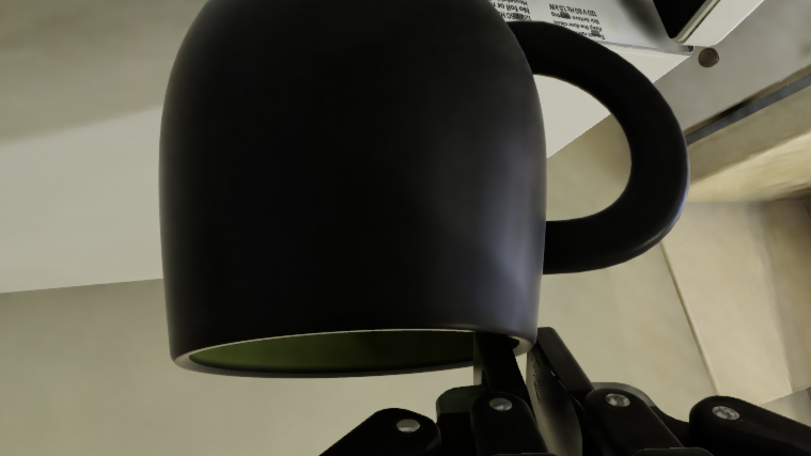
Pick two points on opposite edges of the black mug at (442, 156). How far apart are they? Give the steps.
Real span ≈ 13.2 cm
Edge pixels: (159, 156), (688, 156)
Apparent span = 688 − 159 = 529 px
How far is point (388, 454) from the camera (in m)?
0.104
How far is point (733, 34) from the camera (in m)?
1.027
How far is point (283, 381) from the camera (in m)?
0.643
